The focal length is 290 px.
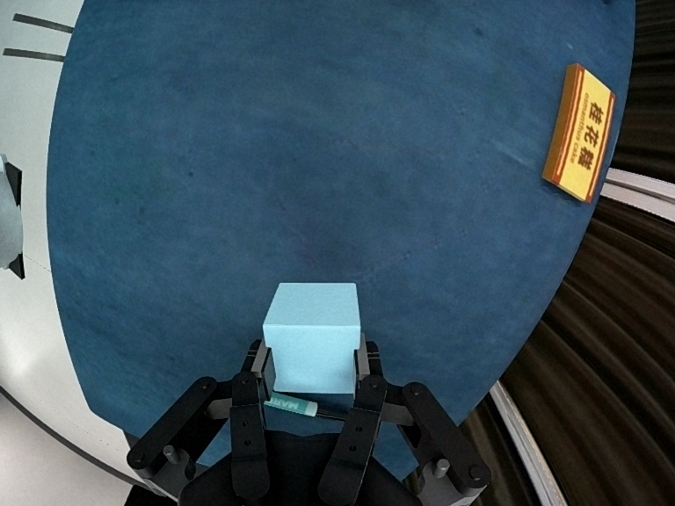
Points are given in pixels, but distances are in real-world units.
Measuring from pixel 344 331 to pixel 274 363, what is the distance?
0.044 metres

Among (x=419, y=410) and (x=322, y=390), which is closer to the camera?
(x=419, y=410)

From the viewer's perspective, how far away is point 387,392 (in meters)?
0.122

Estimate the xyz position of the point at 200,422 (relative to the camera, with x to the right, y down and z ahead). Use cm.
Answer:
(-6.6, 8.2, 11.5)

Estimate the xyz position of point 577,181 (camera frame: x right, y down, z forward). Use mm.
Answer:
(224, -67, 204)

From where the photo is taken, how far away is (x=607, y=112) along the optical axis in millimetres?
176

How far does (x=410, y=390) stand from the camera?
0.115 metres

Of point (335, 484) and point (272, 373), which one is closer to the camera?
point (335, 484)

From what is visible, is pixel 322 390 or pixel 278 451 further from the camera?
pixel 322 390

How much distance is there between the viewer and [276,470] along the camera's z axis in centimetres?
8.0

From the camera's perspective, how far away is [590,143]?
190 millimetres

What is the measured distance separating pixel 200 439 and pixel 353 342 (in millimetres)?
90

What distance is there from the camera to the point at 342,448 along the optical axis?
0.085m

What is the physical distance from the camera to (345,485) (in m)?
0.069

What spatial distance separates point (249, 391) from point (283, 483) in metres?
0.048

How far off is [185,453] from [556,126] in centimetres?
34.7

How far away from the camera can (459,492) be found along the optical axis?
0.072m
